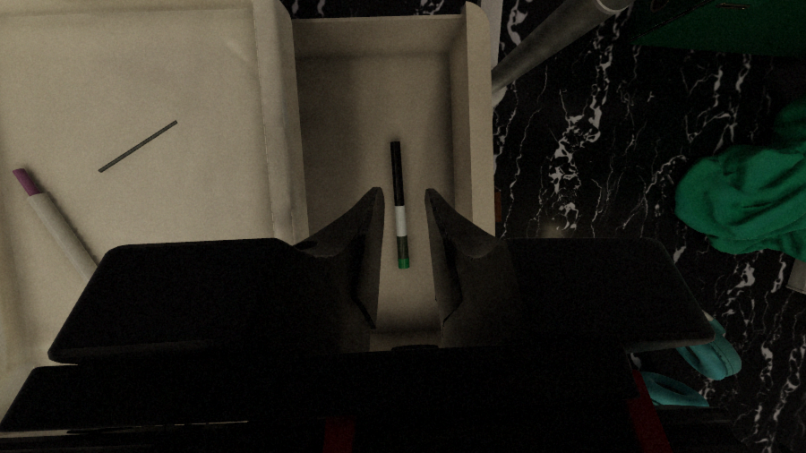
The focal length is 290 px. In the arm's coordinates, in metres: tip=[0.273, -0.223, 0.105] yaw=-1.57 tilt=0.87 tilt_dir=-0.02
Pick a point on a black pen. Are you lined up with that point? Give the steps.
Black pen: at (402, 230)
Where the gripper would land if it went straight down: (403, 174)
Error right in the image ≈ -0.002 m
Error up in the image ≈ -0.050 m
Image right, in the arm's axes = (cos(yaw), sin(yaw)) = (cos(-1.57), sin(-1.57)) = (0.001, -1.000)
Image up, in the arm's axes = (-sin(yaw), cos(yaw)) = (1.000, 0.001)
Move = error right × image right + error up × image up = -0.002 × (0.001, -1.000) + (-0.050) × (1.000, 0.001) = (-0.050, 0.002) m
Target = tip + move = (0.273, -0.223) + (-0.050, 0.002) = (0.223, -0.221) m
Distance to move = √((-0.050)² + 0.002²) = 0.050 m
Lined up (within 0.02 m)? 0.050 ≥ 0.02, so no
